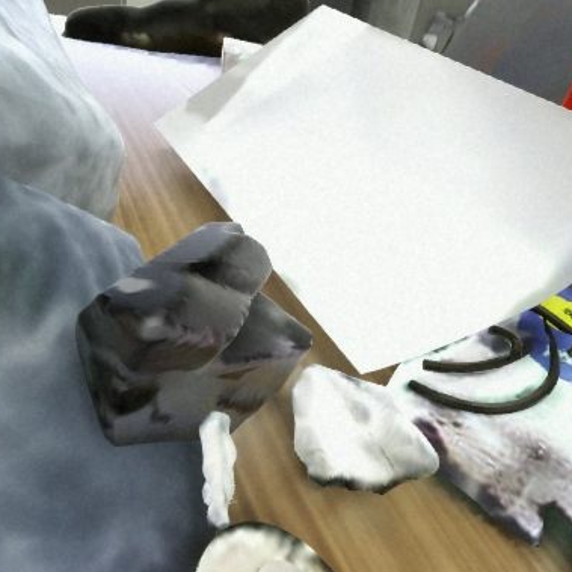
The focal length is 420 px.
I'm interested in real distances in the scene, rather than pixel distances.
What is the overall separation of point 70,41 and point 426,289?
3.182 ft

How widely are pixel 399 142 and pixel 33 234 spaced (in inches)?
8.83

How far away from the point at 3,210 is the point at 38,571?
0.086m

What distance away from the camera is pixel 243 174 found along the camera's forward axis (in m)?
0.302

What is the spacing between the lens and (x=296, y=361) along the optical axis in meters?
0.176

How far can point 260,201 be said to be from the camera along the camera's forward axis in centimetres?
27.9

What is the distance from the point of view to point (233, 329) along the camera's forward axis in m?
0.122

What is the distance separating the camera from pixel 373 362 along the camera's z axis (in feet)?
0.617

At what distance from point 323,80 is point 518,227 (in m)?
0.189

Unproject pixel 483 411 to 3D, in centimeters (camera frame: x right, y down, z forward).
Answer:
(8.5, 5.3, 18.5)

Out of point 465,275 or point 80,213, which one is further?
point 465,275

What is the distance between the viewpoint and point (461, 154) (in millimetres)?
247

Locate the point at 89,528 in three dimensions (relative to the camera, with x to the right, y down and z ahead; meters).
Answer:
(-0.048, 0.059, 0.104)

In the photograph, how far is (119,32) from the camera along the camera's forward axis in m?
0.855

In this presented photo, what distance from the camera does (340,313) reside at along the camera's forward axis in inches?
8.25

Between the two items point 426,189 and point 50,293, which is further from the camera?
point 426,189

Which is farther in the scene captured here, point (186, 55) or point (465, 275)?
point (186, 55)
